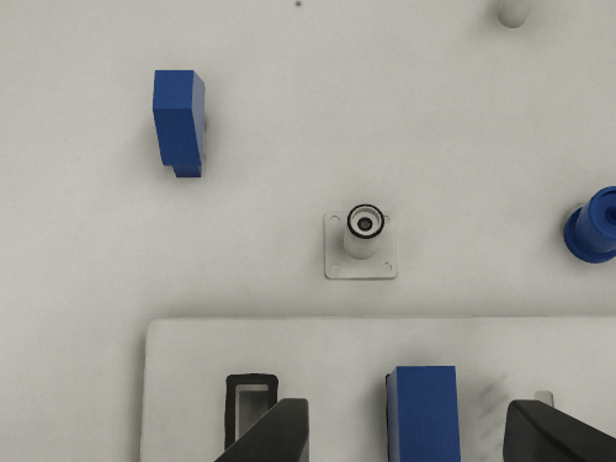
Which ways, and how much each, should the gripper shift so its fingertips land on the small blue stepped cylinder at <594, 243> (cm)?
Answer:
5.1 right, 1.1 up, 6.8 forward
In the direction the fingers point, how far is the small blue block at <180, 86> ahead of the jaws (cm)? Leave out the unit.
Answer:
7.3
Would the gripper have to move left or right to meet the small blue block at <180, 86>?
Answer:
left
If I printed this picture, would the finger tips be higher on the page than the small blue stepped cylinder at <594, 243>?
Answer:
no
